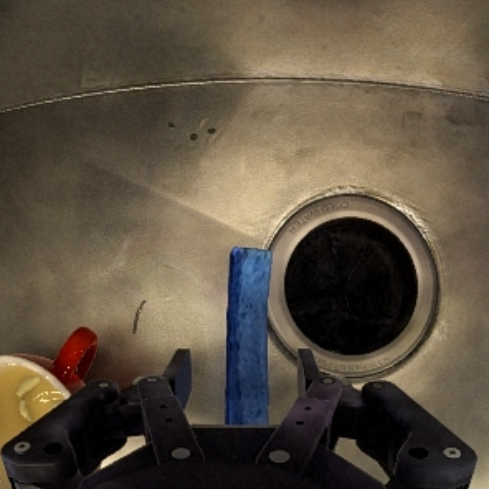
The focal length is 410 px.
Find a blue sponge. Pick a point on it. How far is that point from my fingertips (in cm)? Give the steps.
Where the fingertips would meet: pixel (244, 365), depth ≈ 20.1 cm
Blue sponge: pixel (242, 407), depth ≈ 17.4 cm
Forward = object depth − fingertip depth = 17.4 − 20.1 = -2.7 cm
Right of the fingertips ≈ 0.0 cm
Down from the fingertips ≈ 1.4 cm
Total distance = √(forward² + right² + down²) = √((-2.7)² + 0.0² + 1.4²) = 3.0 cm
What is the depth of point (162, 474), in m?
0.063
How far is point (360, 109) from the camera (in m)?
0.246
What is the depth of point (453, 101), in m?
0.244
